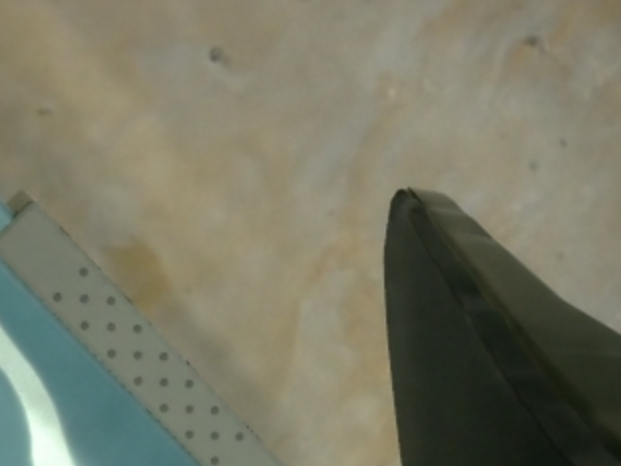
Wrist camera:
The range from the camera to the spot at pixel (x=96, y=150) is 33.0 cm.
The estimated distance from the spot at pixel (x=239, y=373) to the spot at pixel (x=134, y=122) is 7.1 cm.
The vector from the spot at pixel (x=96, y=150) to the spot at pixel (x=76, y=461) has a length of 7.8 cm.
From the viewpoint of this photo, the spot at pixel (x=562, y=321) is 10.7 cm away.
Measured from the camera, the spot at pixel (x=76, y=461) is 34.3 cm away.
Ranking the spot at pixel (x=259, y=222) and the spot at pixel (x=548, y=425) by depth, the farther comes out as the spot at pixel (x=259, y=222).
Looking through the camera, the spot at pixel (x=239, y=373) is about 35.5 cm away.
